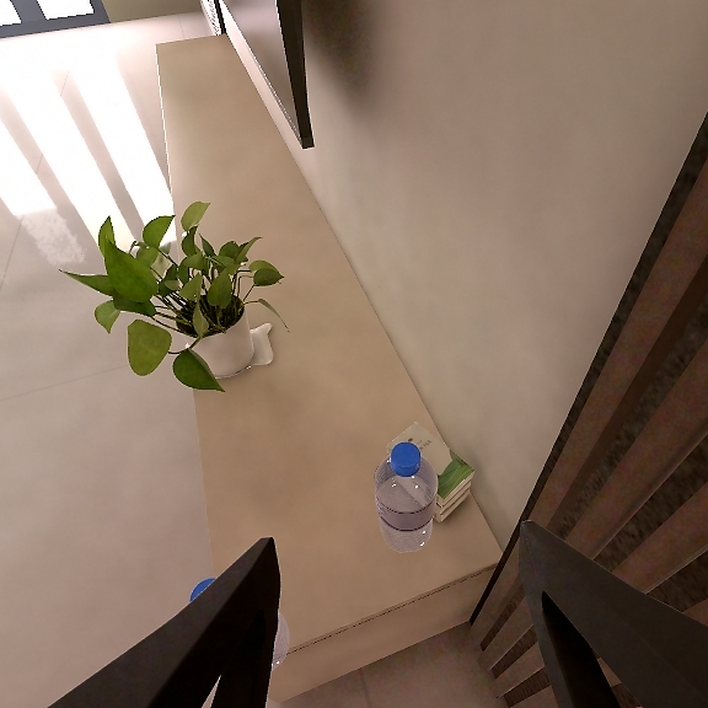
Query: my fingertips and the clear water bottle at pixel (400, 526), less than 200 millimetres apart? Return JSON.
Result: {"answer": false}
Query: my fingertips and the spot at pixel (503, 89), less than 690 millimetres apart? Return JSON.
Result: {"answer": true}
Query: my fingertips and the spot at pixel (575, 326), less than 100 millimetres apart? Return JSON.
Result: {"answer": false}
